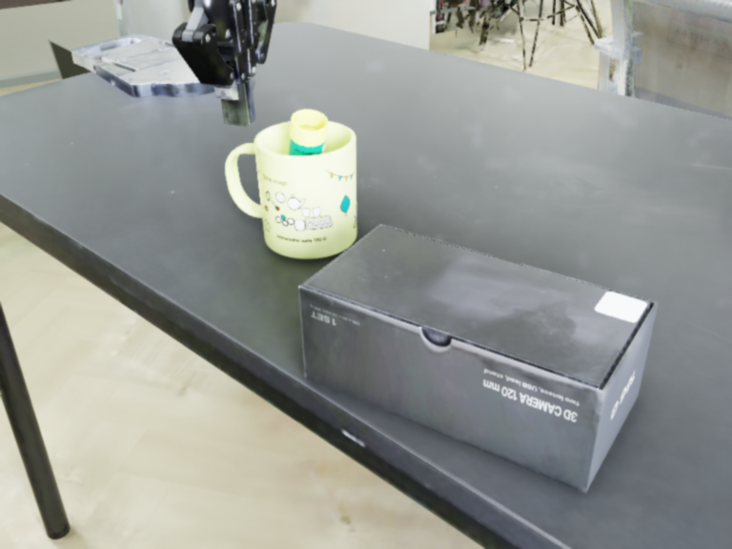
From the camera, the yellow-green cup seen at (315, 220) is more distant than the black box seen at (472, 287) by 16.1 centimeters.
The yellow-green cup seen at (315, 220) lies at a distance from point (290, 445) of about 95.2 centimeters.
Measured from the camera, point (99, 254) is 70.1 centimeters away.
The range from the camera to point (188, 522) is 137.7 centimeters.
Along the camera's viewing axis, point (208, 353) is 67.1 centimeters out.
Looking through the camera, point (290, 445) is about 153.4 centimeters away.
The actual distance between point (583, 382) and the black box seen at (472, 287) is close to 10.6 centimeters.
